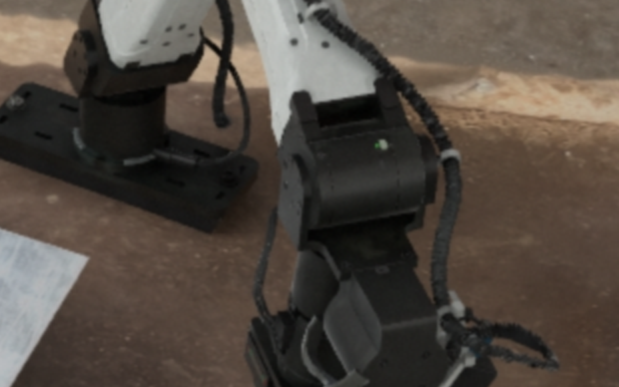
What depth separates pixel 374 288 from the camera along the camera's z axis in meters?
1.814

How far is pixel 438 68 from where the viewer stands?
248.7 centimetres

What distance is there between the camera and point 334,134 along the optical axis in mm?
1823

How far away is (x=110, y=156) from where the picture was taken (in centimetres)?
228.9

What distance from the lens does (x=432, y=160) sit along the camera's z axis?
1842mm

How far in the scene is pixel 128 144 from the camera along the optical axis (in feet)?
7.486

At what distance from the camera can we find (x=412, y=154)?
1.826m
